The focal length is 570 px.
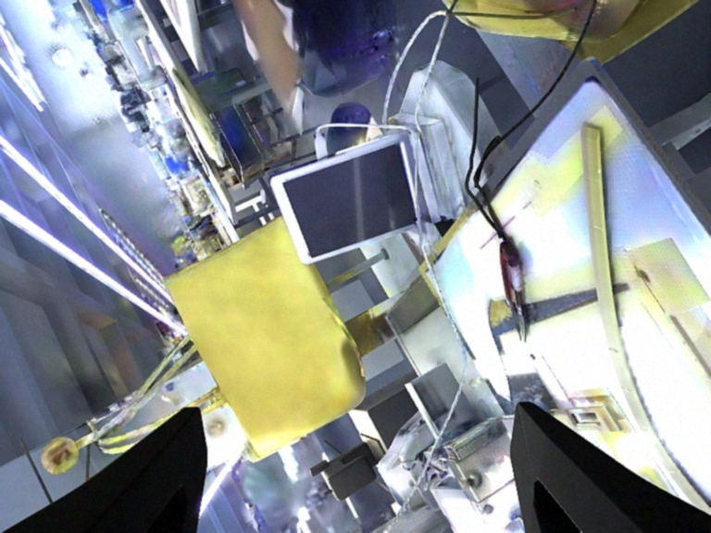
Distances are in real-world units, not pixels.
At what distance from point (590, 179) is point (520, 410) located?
302 mm

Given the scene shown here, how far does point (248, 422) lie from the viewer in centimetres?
109.3

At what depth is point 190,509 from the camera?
10.4cm

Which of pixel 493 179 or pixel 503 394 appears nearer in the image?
pixel 493 179

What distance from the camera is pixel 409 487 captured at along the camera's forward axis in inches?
41.54

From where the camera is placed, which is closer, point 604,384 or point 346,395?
point 604,384

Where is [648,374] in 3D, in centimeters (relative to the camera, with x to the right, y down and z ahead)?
(21.5, 7.9, 42.1)

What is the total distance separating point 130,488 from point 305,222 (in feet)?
2.57

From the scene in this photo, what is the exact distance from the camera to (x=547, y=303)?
507mm

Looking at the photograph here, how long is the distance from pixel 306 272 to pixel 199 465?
3.192ft

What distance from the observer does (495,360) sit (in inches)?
26.50

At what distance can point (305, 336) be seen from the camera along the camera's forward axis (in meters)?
1.06

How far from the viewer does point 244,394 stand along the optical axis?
1.10 meters

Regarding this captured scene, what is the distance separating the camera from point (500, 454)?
2.076 ft

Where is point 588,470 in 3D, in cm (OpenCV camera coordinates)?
(3.3, 2.9, 8.1)

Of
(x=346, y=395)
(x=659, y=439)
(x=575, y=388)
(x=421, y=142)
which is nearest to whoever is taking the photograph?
(x=659, y=439)

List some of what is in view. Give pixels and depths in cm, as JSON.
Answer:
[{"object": "thread snips", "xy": [511, 281], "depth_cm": 53.1}, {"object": "pale yellow strip", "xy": [592, 175], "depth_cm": 36.9}, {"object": "tablet control screen", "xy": [381, 192], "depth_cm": 84.9}, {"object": "hanging yellow bag", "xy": [293, 345], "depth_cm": 106.4}]

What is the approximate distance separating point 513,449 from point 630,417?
0.41 meters
